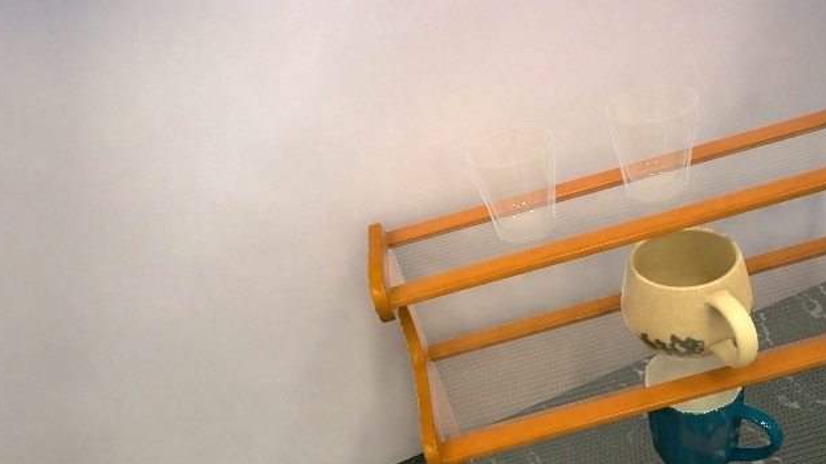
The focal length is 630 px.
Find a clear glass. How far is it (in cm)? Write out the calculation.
Position in the image: (528, 211)
Edges: (503, 128), (540, 238)
Apparent span = √((540 − 503)² + (238 − 128)²) = 116 px
True span ≈ 9.0 cm
Distance = focal length × true span ÷ apparent span = 630 × 9.0 ÷ 116 = 48.9 cm
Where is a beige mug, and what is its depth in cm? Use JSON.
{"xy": [680, 317], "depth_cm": 48.5}
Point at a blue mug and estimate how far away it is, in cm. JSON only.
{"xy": [687, 448], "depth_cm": 55.5}
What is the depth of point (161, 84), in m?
0.447
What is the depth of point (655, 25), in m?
0.545
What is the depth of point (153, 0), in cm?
42.0
